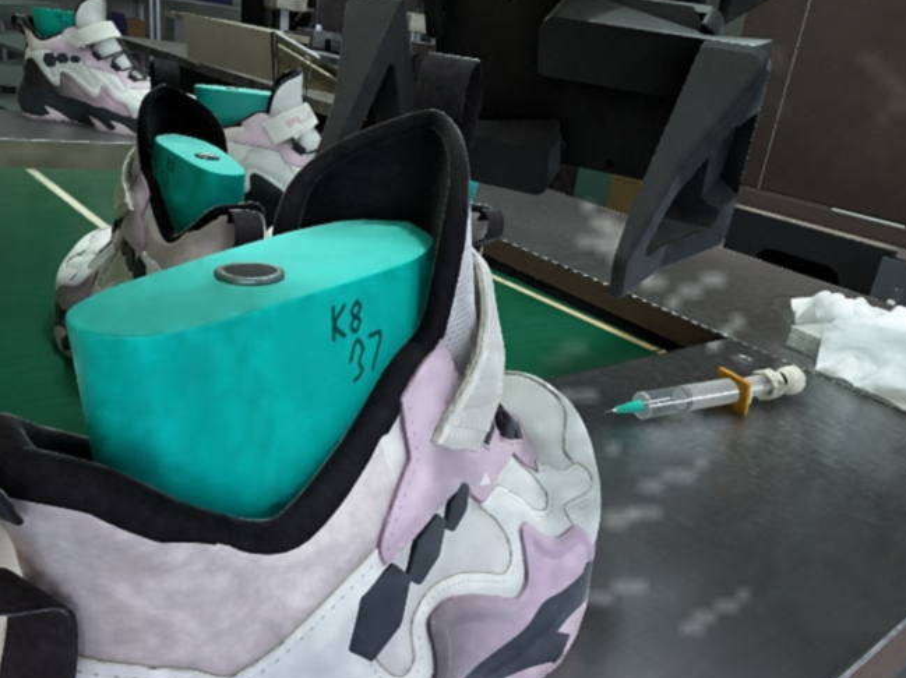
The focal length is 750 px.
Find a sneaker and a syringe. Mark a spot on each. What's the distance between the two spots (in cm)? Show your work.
Sneaker: at (67, 49), depth ≈ 102.9 cm
Syringe: at (790, 384), depth ≈ 49.2 cm
Gap in the image plane ≈ 88.4 cm
Depth gap = 102.9 - 49.2 = 53.7 cm
Total distance = √(gap in the image plane² + depth gap²) = √(88.4² + 53.7²) = 103.4 cm
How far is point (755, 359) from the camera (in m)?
0.57
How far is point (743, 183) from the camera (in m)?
2.02
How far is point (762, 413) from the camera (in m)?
0.48
